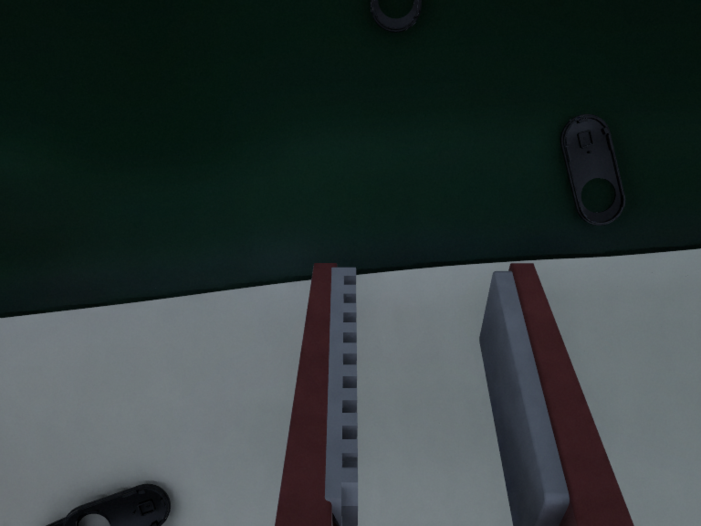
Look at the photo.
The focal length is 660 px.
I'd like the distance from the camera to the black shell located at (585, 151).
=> 191 millimeters
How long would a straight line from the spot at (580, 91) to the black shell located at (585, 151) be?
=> 17 millimeters
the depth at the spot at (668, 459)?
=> 199 millimeters
